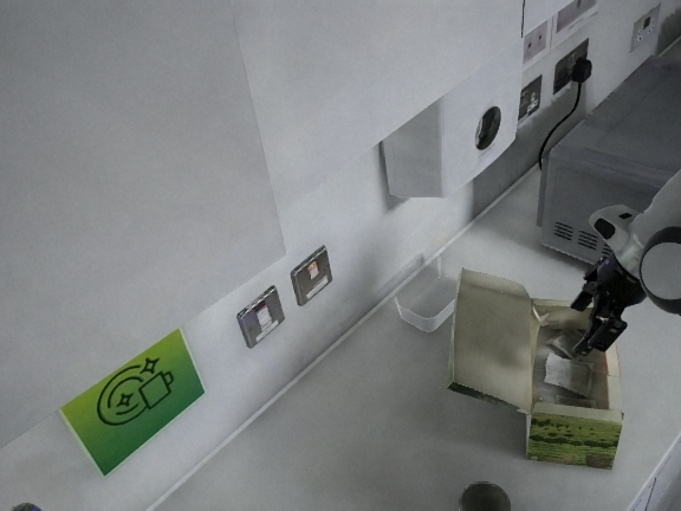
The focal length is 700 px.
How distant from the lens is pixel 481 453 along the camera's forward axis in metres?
1.173

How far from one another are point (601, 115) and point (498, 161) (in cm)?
24.9

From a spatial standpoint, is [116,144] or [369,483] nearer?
[116,144]

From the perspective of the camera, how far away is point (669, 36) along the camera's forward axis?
206.3 cm

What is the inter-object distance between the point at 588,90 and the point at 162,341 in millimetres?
1295

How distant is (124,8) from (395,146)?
32.81 inches

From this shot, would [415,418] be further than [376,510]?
Yes

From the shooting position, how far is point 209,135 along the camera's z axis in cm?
50.9

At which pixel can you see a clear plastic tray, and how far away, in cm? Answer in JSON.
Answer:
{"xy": [420, 302], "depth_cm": 144.3}

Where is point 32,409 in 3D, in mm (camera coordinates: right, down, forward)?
(-229, 115, 505)

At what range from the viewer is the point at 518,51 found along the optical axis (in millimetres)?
1202

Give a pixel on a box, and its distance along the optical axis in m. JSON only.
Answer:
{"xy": [494, 373], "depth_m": 1.119}

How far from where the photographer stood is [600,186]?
4.304ft

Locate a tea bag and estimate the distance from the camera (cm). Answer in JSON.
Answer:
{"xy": [560, 375], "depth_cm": 116.9}

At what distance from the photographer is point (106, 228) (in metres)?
0.482

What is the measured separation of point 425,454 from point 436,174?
47.3 centimetres

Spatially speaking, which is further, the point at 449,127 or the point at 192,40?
the point at 449,127

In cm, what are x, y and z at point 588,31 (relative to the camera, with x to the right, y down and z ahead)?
(57.5, -52.2, 166.3)

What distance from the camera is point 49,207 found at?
0.444 meters

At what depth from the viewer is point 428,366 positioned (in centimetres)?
132.1
